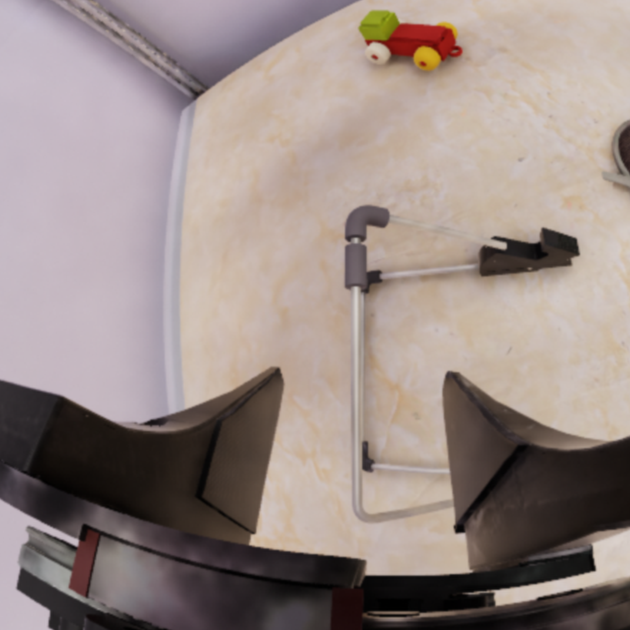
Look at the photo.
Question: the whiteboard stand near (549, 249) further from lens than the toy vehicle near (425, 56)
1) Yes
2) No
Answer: 2)

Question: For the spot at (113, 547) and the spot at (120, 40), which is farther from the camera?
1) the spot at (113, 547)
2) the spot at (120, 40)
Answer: 2)

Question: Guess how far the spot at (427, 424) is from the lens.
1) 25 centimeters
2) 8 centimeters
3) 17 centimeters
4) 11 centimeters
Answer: 1)

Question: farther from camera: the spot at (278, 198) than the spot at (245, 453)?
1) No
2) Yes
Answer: 2)

